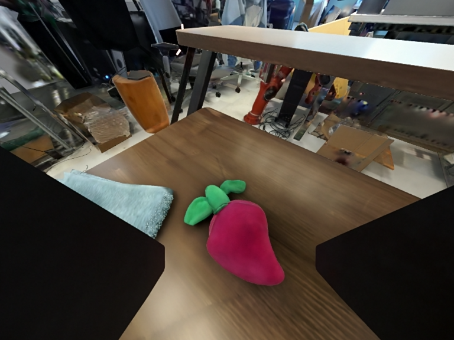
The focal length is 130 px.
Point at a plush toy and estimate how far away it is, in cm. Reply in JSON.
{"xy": [233, 231], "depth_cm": 10.9}
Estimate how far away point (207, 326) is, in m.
0.104
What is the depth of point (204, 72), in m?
0.284
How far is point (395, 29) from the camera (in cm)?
68.6
